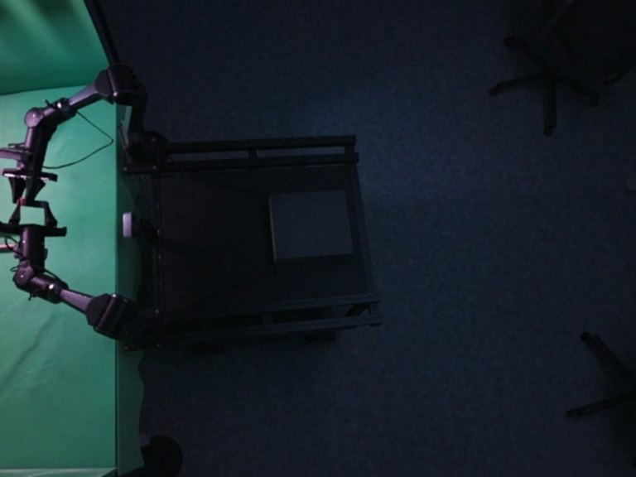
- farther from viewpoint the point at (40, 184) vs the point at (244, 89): The point at (244, 89)
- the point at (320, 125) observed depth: 2.79 metres
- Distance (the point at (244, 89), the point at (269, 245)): 1.28 metres
